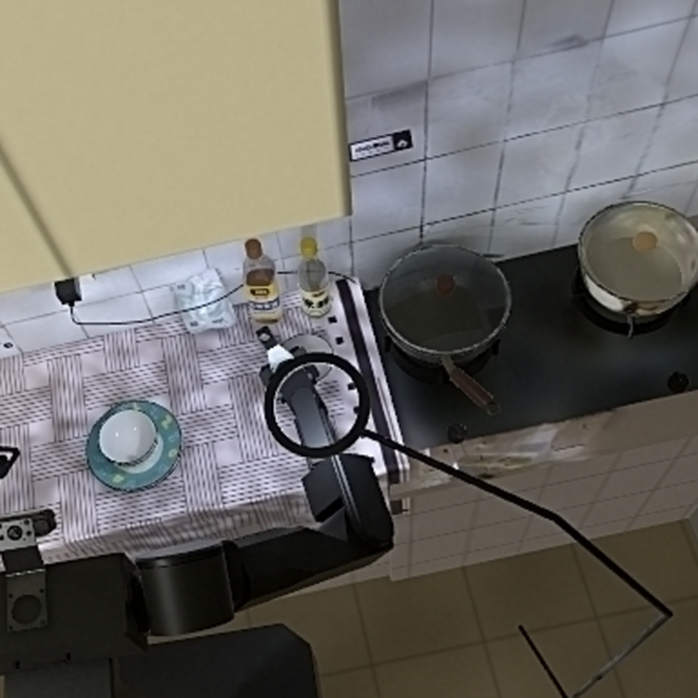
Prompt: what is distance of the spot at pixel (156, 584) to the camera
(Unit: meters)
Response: 1.18

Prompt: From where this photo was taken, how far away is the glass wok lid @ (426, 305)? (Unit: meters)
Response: 1.88

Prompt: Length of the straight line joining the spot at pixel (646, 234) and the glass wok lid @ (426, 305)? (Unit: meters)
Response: 0.46

